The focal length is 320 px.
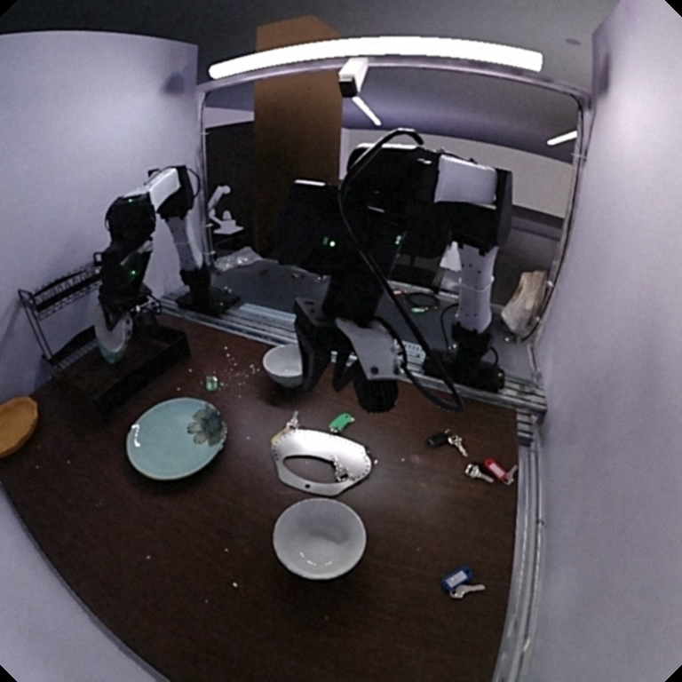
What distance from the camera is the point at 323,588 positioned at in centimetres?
33.8

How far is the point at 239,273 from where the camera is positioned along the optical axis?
1.227 meters

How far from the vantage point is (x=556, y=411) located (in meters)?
0.580

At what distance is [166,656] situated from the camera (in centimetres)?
22.0

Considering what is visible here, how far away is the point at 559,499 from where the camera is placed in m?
0.428

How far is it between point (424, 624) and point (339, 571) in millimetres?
140

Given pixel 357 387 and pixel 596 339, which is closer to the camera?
pixel 357 387

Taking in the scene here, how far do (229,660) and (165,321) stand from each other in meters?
0.897

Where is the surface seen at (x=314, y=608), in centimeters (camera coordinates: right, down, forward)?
(-3.3, 33.9, 31.2)

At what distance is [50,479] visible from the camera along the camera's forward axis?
0.397 metres

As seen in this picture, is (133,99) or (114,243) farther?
(133,99)

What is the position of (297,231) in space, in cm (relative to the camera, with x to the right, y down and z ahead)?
(-3.4, -8.4, 23.8)

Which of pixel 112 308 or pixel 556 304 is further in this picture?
pixel 556 304

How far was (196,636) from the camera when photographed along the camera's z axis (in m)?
0.256

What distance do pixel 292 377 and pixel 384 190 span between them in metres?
0.435

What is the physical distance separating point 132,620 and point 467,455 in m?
0.601

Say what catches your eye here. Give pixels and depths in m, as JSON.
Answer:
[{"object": "light blue plate", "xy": [180, 450], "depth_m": 0.505}, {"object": "black dish rack", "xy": [130, 386], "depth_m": 0.571}, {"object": "bowl", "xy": [312, 531], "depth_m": 0.399}, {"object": "grey key holder plate", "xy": [354, 461], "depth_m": 0.517}, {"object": "beige bag", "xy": [523, 304], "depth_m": 0.857}]

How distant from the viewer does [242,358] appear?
761mm
